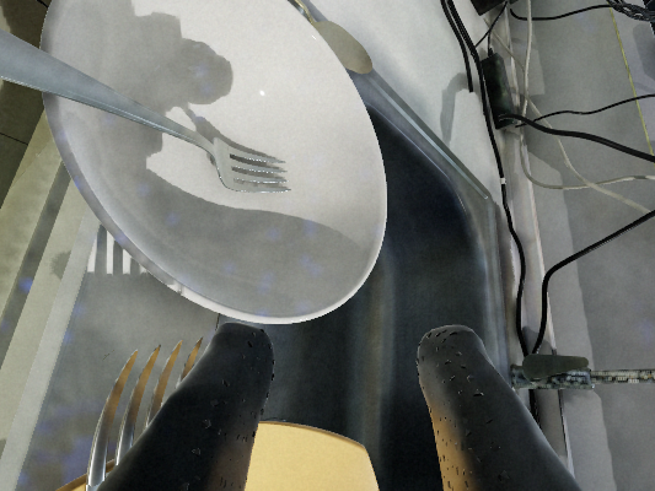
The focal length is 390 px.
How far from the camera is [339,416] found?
21.54 inches

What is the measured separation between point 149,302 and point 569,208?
0.647m

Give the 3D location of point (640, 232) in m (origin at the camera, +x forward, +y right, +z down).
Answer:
(0.538, 0.453, -0.019)

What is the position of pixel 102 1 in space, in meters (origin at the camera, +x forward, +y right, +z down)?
(0.150, -0.083, -0.090)

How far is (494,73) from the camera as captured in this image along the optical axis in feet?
2.312

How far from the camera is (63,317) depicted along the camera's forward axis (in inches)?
6.84

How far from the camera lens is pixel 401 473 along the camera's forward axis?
0.513m

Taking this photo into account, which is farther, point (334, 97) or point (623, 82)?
point (623, 82)

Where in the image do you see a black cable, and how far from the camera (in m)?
(549,274), 0.505 m

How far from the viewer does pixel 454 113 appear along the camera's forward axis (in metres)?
0.560

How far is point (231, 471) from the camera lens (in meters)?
0.068

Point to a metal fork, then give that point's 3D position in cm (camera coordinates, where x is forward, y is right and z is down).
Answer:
(106, 426), at (10.8, -5.8, 4.8)

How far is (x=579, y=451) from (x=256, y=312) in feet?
1.875

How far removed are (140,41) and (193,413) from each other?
0.179m

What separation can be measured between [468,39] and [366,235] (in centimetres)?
58.7

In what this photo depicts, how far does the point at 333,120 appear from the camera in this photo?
0.802 feet

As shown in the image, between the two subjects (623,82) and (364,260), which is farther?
(623,82)

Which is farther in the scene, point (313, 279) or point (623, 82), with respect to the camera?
point (623, 82)

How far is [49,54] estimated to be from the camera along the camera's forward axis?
11.8cm
